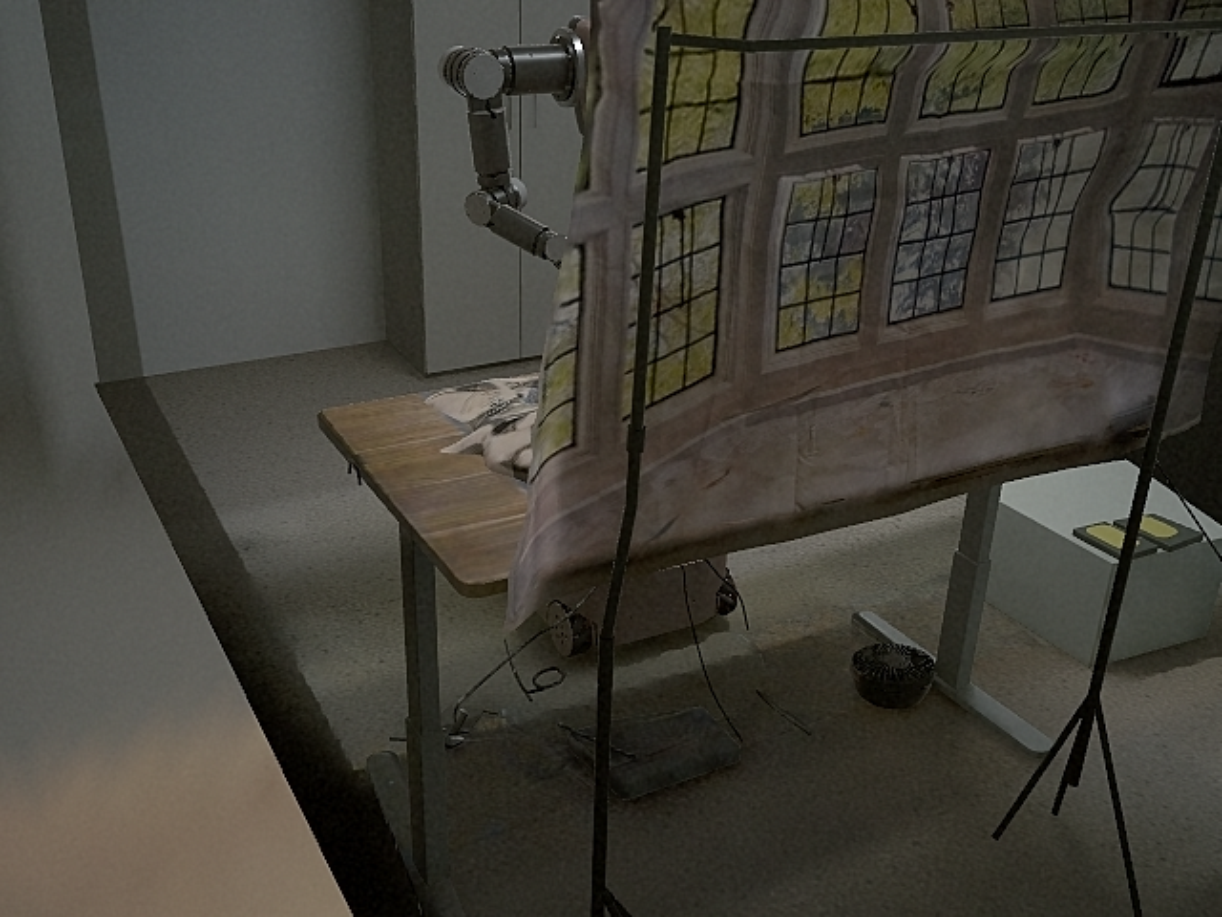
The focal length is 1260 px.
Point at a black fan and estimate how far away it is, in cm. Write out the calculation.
Location: (898, 686)
Opposite edges: (851, 676), (935, 676)
Span in the image = 935 - 851 = 84 px
Actual span ≈ 19.9 cm
Distance from the camera = focal length * actual span / span in the image = 1260 * 19.9 / 84 = 298.5 cm
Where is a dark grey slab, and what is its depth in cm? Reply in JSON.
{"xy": [661, 746], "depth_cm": 283.2}
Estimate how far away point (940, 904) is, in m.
2.492
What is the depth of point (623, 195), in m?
1.682
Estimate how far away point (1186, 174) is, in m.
2.281
